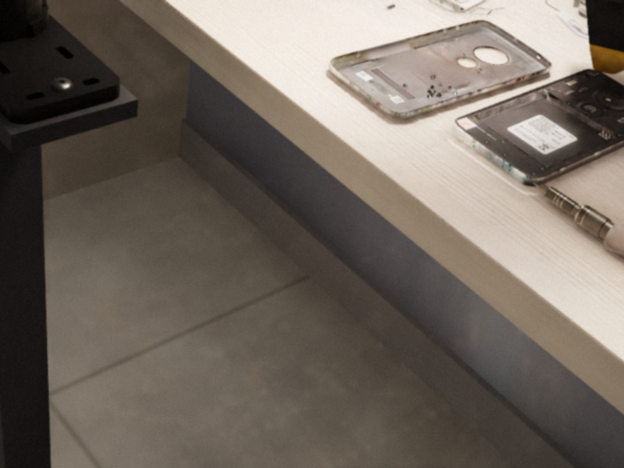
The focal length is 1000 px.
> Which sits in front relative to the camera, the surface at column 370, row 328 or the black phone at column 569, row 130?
black phone at column 569, row 130
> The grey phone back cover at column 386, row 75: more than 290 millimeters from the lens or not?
yes
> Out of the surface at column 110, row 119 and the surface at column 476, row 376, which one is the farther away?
surface at column 476, row 376
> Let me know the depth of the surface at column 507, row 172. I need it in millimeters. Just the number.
586
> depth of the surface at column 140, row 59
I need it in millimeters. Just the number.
1627
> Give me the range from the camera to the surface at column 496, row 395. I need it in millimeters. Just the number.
1363
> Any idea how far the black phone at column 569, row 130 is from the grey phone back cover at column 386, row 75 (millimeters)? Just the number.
123
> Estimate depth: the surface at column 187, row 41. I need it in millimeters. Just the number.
687
